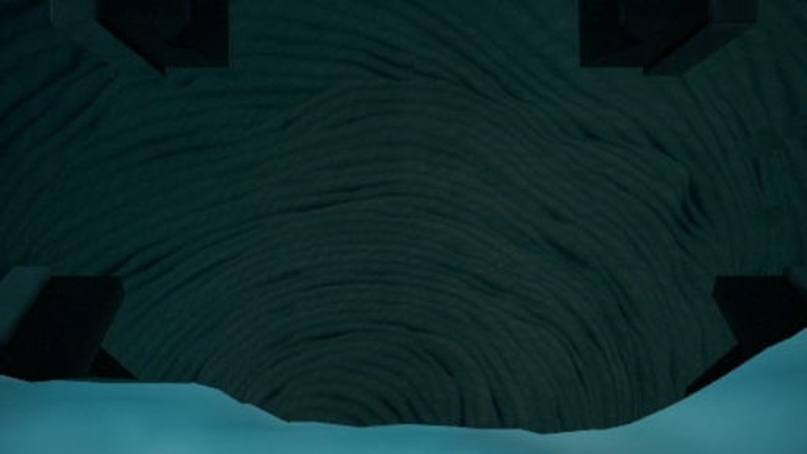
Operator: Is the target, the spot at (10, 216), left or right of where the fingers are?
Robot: Left
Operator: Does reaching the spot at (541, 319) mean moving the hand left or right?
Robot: Right
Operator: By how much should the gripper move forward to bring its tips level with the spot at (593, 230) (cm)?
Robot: 6.0 cm
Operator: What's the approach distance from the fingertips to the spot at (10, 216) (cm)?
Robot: 1.2 cm
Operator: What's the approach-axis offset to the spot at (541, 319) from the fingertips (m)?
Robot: 0.077 m
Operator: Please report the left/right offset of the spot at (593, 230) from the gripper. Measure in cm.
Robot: Right by 3.8 cm
